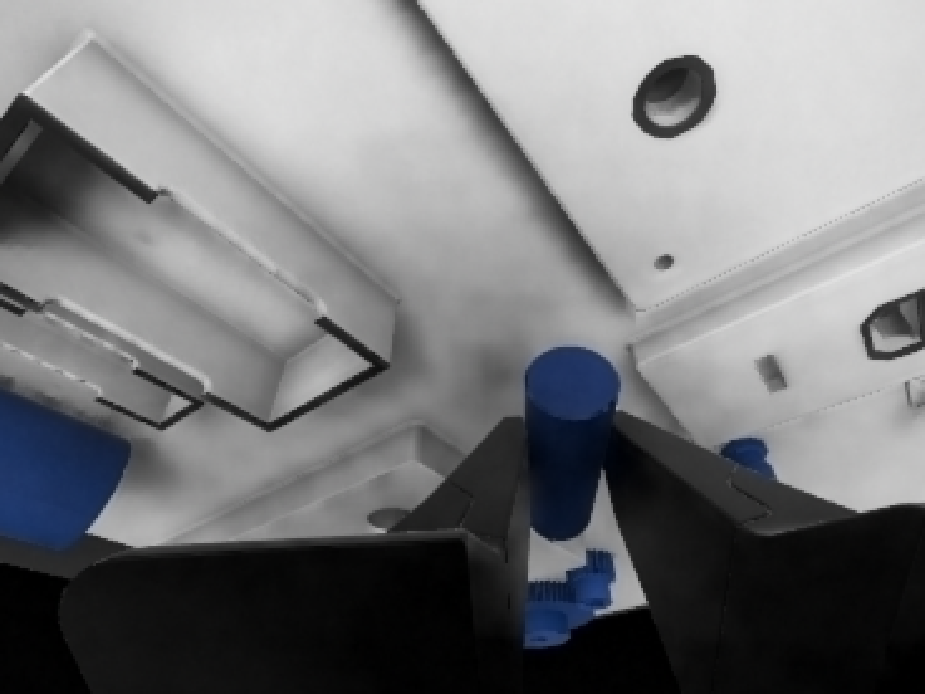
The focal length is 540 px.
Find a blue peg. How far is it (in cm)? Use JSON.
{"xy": [571, 443], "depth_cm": 9.2}
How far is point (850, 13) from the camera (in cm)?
7.4
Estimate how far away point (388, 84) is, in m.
0.087
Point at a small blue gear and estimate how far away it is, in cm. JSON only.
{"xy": [591, 589], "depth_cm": 23.4}
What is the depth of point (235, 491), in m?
0.189
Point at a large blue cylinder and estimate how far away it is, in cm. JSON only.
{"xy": [6, 479], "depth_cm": 12.7}
